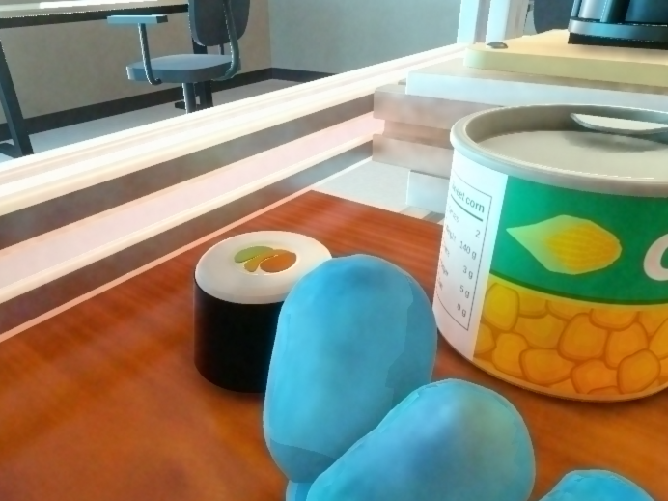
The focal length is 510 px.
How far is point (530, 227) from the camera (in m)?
0.106
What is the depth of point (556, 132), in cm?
14.5
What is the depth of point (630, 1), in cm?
18.5
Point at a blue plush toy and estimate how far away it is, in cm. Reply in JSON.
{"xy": [446, 444], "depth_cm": 5.1}
